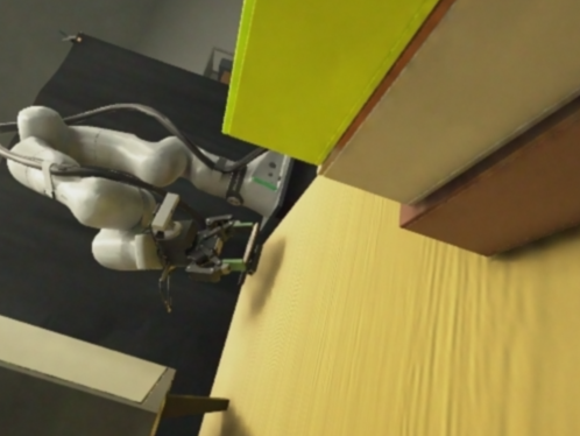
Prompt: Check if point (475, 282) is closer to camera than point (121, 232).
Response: Yes.

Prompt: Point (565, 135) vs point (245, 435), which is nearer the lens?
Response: Point (565, 135).

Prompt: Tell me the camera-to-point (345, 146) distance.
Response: 4.5in.

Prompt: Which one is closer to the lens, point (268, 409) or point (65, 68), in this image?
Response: Point (268, 409).

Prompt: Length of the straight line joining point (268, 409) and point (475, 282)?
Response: 11.4in.

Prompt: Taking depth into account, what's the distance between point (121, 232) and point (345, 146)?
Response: 24.4in.

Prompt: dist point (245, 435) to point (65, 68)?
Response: 82.2in.

